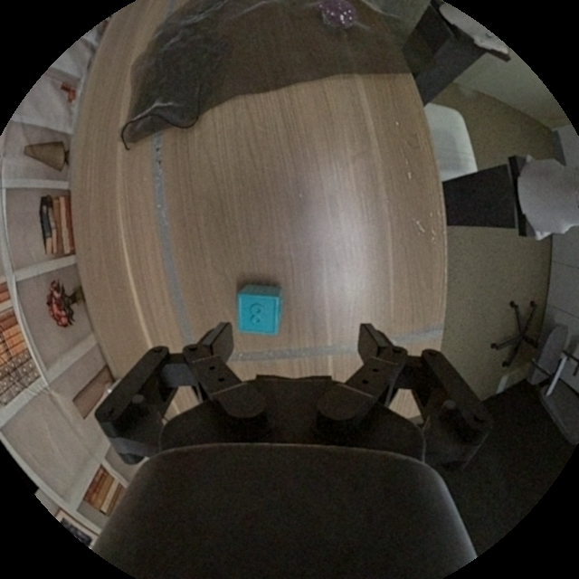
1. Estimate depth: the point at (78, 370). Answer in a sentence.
The depth of the point at (78, 370) is 30 cm.
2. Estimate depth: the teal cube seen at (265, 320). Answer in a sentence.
The depth of the teal cube seen at (265, 320) is 29 cm.
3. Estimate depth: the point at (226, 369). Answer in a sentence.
The depth of the point at (226, 369) is 8 cm.
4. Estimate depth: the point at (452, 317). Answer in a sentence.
The depth of the point at (452, 317) is 122 cm.
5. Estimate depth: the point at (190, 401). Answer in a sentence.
The depth of the point at (190, 401) is 41 cm.
